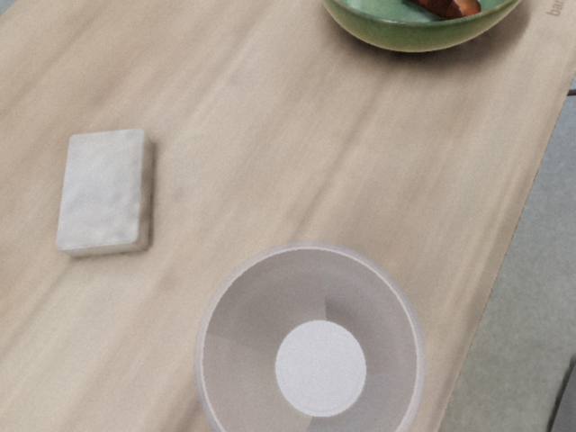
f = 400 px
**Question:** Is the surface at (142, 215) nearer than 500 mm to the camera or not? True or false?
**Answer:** true

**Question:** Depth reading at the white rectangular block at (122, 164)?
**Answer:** Roughly 338 mm.

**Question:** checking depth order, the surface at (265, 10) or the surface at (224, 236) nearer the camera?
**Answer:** the surface at (224, 236)

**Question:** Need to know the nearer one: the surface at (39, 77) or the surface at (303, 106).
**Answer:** The surface at (303, 106) is in front.

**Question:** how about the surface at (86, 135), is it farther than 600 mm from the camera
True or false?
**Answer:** false

